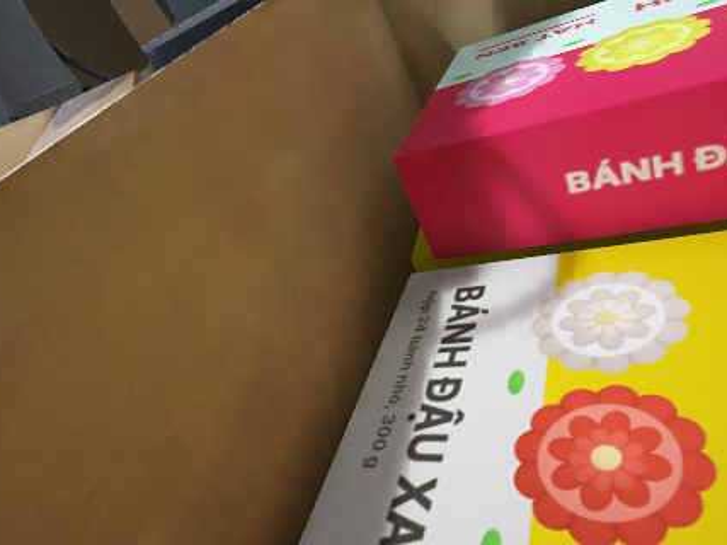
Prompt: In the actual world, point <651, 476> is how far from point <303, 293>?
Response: 11.7 centimeters

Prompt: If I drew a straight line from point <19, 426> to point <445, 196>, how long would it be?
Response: 16.1 centimeters

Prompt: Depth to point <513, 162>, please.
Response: 20.0 centimeters

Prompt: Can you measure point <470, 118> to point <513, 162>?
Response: 3.0 centimeters

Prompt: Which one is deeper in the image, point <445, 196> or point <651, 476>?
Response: point <445, 196>

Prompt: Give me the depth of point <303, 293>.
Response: 19.2 centimeters

